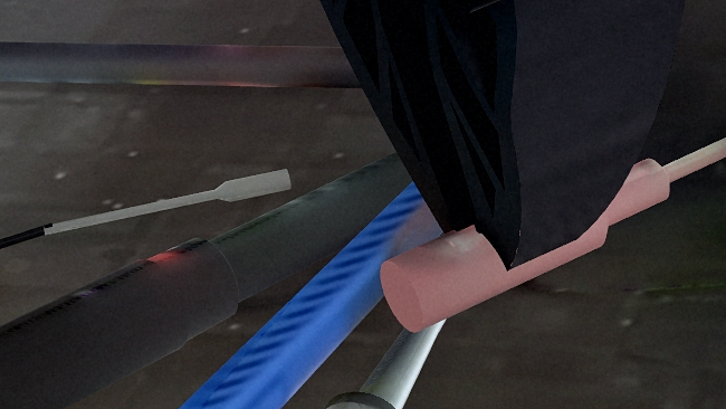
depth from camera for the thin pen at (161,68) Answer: The thin pen at (161,68) appears at a camera distance of 24.1 inches.
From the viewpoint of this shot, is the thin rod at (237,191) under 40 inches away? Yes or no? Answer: Yes
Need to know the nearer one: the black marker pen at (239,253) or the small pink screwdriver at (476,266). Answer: Of the black marker pen at (239,253) and the small pink screwdriver at (476,266), nearest the camera position is the small pink screwdriver.
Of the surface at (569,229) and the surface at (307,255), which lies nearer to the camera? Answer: Of the surface at (569,229) and the surface at (307,255), the camera is closer to the surface at (569,229).
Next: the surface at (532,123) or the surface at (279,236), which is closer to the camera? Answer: In the comparison between the surface at (532,123) and the surface at (279,236), the closer to the camera is the surface at (532,123).
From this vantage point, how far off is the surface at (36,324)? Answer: The scene depth at the surface at (36,324) is 20.2 inches.
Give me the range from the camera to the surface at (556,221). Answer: The camera is separated from the surface at (556,221) by 15.2 inches.
